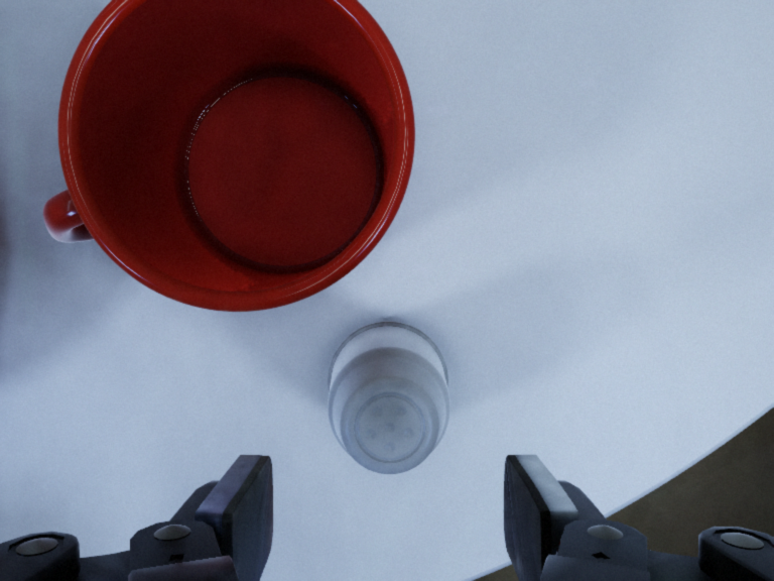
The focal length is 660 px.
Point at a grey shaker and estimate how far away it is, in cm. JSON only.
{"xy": [391, 359], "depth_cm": 19.6}
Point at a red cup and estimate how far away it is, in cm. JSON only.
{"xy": [245, 215], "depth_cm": 24.8}
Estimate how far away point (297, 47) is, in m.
0.220
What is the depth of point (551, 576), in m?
0.078
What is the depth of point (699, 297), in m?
0.254
